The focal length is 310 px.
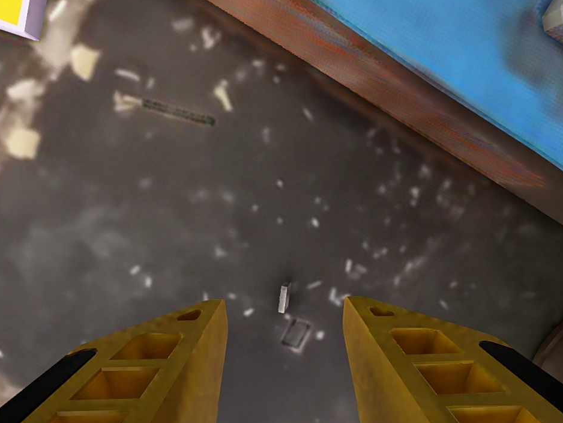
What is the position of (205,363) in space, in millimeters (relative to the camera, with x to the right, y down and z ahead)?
(-18, 35, 72)

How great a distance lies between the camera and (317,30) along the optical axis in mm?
110

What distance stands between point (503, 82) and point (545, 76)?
0.014 m

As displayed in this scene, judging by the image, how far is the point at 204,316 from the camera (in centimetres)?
7.8

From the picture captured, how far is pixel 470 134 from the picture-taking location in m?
0.122

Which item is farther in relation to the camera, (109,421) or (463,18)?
(463,18)

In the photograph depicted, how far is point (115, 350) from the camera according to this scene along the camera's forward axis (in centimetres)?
6.3

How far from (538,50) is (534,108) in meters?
0.018

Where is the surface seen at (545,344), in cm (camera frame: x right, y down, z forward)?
(13.6, 6.9, 16.0)

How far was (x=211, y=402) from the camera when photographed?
7.7 cm

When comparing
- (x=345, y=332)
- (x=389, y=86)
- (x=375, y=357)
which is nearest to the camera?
(x=375, y=357)

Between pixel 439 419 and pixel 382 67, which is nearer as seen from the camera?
pixel 439 419

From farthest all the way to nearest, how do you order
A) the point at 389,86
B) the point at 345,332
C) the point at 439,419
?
1. the point at 389,86
2. the point at 345,332
3. the point at 439,419

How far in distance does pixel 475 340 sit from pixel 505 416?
1.8 cm

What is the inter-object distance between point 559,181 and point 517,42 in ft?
0.189

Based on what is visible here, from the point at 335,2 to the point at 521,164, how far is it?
96 mm

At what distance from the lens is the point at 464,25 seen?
0.094 metres

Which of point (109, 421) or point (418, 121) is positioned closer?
point (109, 421)

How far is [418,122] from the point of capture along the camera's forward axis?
0.136 metres

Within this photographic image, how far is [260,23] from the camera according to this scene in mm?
126

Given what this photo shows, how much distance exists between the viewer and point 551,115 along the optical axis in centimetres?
9.7

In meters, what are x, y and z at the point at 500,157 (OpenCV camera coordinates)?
(0.089, -0.022, 0.126)
